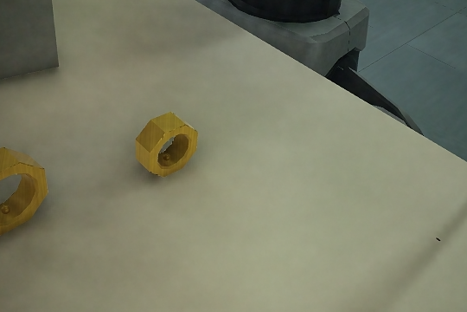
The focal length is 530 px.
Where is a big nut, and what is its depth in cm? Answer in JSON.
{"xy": [6, 211], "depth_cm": 18.1}
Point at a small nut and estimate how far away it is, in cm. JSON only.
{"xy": [184, 133], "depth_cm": 20.6}
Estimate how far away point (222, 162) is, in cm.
22.6
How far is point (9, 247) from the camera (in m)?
0.177
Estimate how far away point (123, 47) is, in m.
0.282
